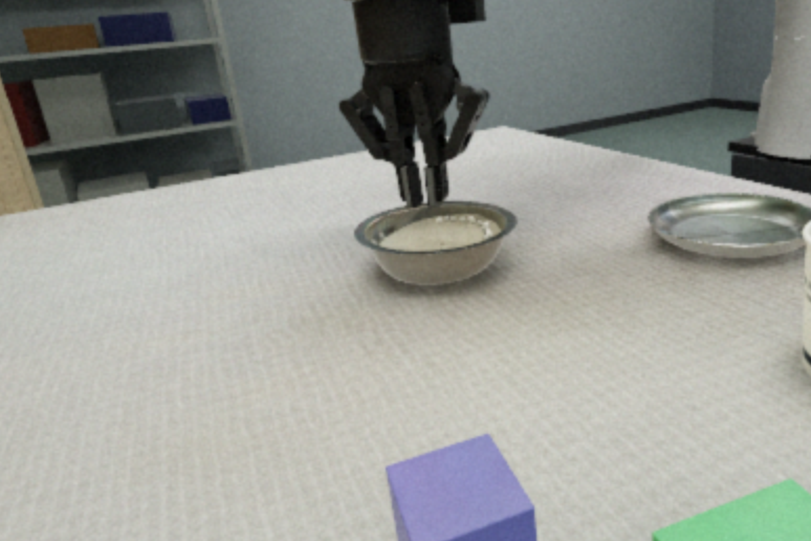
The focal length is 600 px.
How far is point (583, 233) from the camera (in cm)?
56.6
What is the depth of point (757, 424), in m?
0.295
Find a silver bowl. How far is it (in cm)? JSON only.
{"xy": [376, 227], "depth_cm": 53.0}
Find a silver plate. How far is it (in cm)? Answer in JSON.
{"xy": [698, 227], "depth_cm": 55.4}
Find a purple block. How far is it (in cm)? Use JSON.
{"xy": [445, 523], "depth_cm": 16.2}
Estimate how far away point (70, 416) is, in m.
0.352
